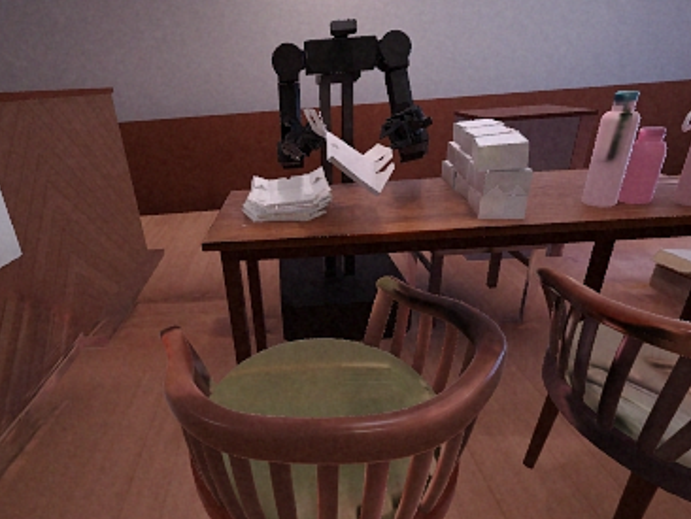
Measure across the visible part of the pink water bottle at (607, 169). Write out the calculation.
Actual size ≈ 28.8 cm
Endpoints: (598, 207), (624, 102)
Size in pixels = √((624 - 598)² + (207 - 102)²) = 108 px
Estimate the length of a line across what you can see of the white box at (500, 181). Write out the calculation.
Actual size ≈ 17.9 cm
Endpoints: (466, 177), (530, 185)
Size in pixels = √((530 - 466)² + (185 - 177)²) = 64 px
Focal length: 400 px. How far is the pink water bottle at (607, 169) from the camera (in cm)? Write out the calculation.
Distance = focal length × actual size / size in pixels = 400 × 28.8 / 108 = 106.7 cm
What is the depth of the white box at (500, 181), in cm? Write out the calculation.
Distance = focal length × actual size / size in pixels = 400 × 17.9 / 64 = 111.9 cm
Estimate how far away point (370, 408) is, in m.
0.839
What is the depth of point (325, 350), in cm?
103.3
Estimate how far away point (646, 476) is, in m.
0.756
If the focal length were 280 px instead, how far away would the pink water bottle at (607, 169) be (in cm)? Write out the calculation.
Distance = focal length × actual size / size in pixels = 280 × 28.8 / 108 = 74.7 cm
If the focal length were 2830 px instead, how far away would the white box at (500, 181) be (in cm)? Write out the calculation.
Distance = focal length × actual size / size in pixels = 2830 × 17.9 / 64 = 791.5 cm
